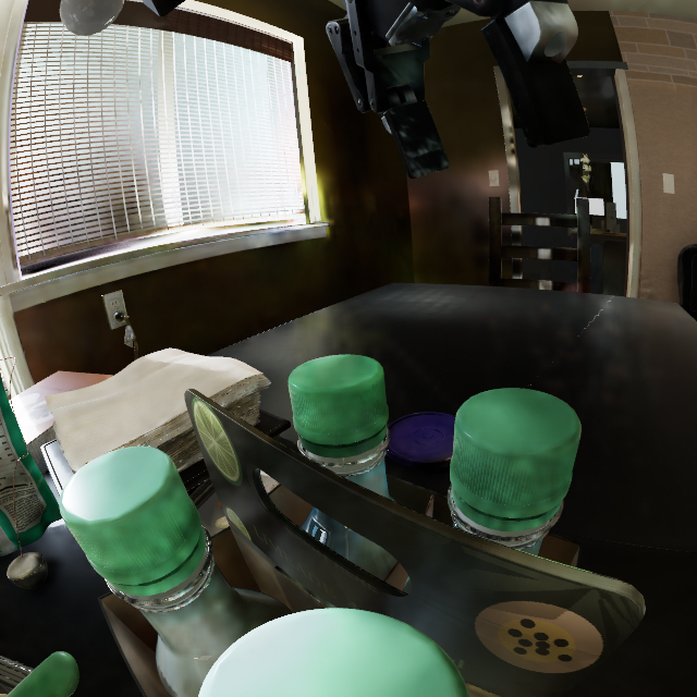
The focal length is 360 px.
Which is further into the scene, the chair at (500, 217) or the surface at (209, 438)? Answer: chair at (500, 217)
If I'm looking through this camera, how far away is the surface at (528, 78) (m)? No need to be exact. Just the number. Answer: 0.06
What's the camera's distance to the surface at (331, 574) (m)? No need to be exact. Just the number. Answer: 0.06
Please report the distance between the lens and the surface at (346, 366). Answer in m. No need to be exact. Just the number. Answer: 0.09
